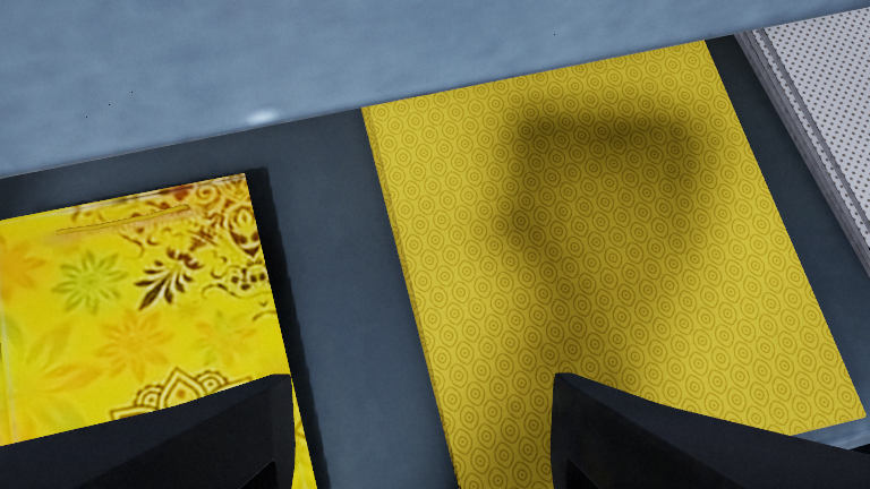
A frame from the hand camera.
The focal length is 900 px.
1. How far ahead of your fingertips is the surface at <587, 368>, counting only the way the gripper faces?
about 29.8 centimeters
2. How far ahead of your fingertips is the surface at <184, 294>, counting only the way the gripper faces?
about 32.2 centimeters
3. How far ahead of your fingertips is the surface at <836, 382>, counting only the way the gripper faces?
about 29.2 centimeters
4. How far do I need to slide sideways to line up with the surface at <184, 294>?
left 13.1 centimeters
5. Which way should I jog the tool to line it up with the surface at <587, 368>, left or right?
right
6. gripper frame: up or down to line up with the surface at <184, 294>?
down
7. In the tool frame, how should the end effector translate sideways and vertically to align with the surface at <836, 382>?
right 20.7 centimeters / down 15.1 centimeters
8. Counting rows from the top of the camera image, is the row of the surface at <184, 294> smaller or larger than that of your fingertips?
smaller
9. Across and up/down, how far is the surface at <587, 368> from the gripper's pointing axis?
right 8.0 centimeters / down 14.7 centimeters
